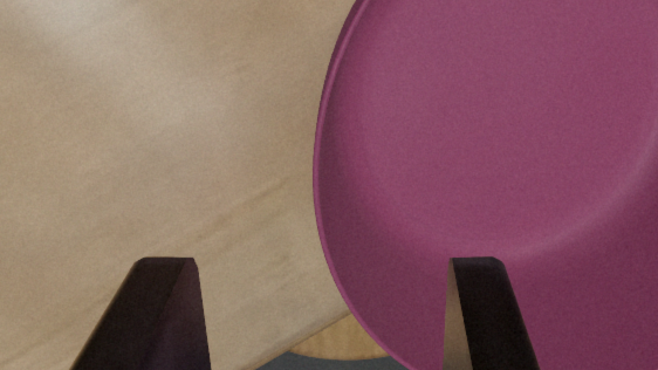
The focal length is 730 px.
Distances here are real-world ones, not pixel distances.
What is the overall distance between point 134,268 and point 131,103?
0.296 ft

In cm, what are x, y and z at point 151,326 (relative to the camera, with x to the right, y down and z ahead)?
(-1.8, 1.4, 7.4)

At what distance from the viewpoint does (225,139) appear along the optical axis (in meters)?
0.176

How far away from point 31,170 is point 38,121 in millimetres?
12

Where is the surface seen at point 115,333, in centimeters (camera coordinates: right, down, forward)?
(-2.1, 1.5, 7.3)

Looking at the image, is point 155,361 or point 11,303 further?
point 11,303

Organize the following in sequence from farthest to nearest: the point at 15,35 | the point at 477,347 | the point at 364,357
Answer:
1. the point at 364,357
2. the point at 15,35
3. the point at 477,347

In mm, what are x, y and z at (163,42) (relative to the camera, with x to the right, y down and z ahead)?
(-37, -32, 165)

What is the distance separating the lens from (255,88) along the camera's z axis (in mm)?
172

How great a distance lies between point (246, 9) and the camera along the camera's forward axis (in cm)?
16.5

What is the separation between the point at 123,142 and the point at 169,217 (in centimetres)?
2.2

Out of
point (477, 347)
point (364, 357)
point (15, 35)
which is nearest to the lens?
point (477, 347)

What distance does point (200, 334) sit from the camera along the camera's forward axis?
0.092 meters

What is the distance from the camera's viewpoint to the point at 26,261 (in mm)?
178

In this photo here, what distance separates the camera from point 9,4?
15.6 centimetres

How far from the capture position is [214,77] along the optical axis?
17.0cm

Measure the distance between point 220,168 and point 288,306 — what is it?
0.044 meters

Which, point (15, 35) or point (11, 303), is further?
point (11, 303)

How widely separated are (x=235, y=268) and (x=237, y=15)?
0.211 ft

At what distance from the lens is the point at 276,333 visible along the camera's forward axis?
19.9cm

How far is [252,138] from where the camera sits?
177 millimetres

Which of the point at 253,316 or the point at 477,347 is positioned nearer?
the point at 477,347

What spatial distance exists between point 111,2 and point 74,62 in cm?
1.6
